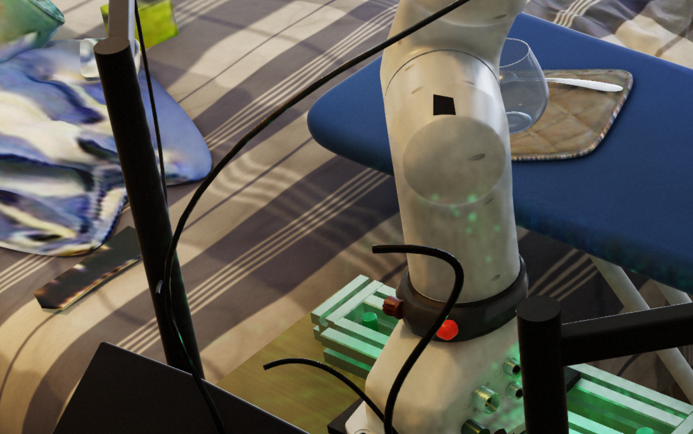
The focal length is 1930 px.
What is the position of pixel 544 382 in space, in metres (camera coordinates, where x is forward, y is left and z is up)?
(1.515, -0.156, -0.130)

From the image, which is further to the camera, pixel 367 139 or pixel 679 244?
pixel 367 139

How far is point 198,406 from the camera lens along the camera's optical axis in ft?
5.985

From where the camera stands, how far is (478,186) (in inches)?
67.67

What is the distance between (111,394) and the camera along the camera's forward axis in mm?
1862

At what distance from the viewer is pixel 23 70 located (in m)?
2.931

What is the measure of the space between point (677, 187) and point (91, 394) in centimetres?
69.5

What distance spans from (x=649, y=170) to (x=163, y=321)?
1.938 feet

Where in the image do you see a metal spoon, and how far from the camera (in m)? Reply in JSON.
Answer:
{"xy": [600, 87], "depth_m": 2.316}

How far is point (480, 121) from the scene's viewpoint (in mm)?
1700

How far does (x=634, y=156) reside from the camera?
2.195m

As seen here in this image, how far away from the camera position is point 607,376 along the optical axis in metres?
1.973

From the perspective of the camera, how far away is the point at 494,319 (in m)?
1.877

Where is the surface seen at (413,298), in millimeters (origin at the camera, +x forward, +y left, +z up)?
(1892, -66, -80)

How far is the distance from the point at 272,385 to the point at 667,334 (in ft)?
2.251

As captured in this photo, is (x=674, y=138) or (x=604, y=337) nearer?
(x=604, y=337)

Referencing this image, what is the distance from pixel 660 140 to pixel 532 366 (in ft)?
2.511

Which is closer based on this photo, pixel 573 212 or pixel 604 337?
pixel 604 337
